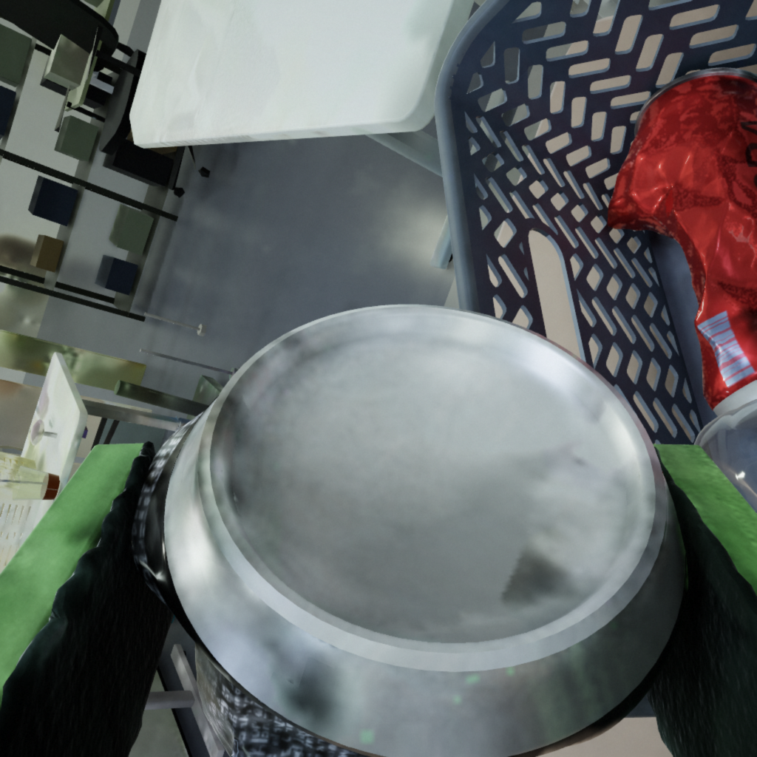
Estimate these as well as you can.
distance camera to the blue-grey basket at (450, 90) (millimetres) = 244
the blue-grey basket at (450, 90) offset left or right of the jaws (millimetres) = right 25
Wrist-cam up/down from the gripper's centerline toward the blue-grey basket at (450, 90) = up
